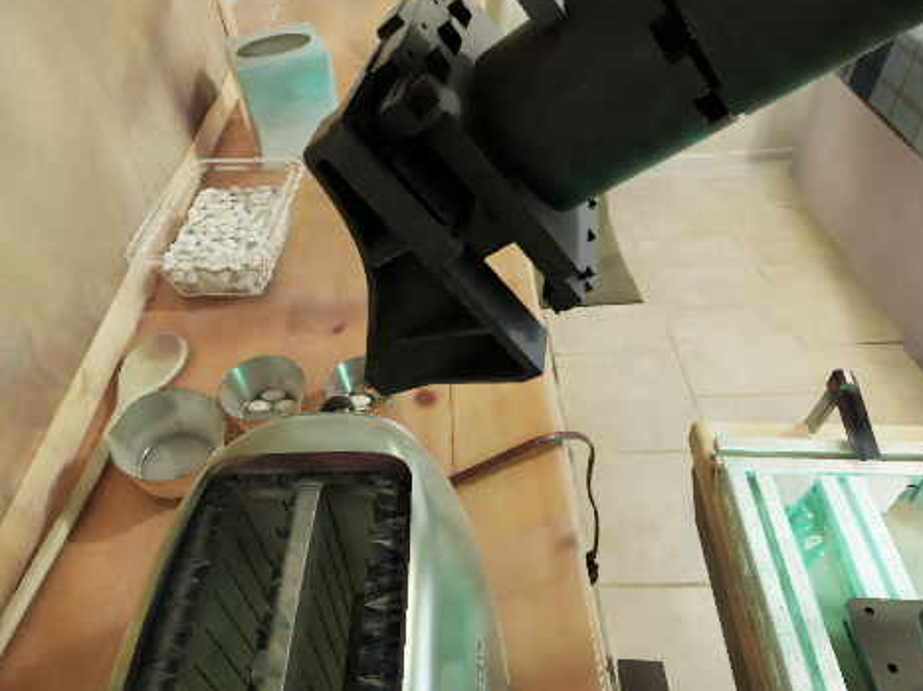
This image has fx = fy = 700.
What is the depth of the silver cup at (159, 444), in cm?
52.7
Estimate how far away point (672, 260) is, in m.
2.046
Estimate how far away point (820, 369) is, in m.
1.700
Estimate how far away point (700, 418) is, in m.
1.620
